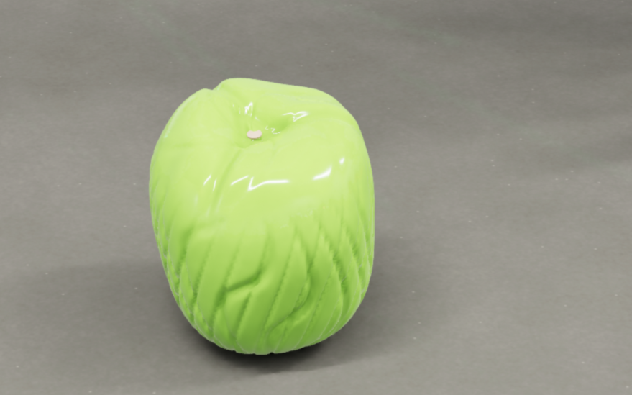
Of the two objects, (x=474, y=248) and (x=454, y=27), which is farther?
(x=454, y=27)

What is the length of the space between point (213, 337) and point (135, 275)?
6.2cm

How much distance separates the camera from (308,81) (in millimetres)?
801

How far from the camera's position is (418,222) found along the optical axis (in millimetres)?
705

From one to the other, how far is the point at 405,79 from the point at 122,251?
0.165 m

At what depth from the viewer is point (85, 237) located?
0.695 meters

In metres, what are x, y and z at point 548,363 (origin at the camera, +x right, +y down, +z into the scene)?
(0.070, 0.050, 0.630)

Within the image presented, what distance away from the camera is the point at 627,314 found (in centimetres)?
65.5

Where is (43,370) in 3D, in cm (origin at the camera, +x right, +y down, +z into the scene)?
(-8.2, 5.2, 62.5)

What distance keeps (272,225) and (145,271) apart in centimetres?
10.1

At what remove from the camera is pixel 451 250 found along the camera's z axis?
68.9 centimetres

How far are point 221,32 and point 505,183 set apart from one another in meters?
0.164

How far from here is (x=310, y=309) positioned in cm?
60.7

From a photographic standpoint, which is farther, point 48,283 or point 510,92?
point 510,92

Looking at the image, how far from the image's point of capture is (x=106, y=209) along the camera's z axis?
71.2cm

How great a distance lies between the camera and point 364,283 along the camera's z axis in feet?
2.034

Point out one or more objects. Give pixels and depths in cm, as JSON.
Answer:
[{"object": "green apple", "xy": [277, 284], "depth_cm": 59.6}]
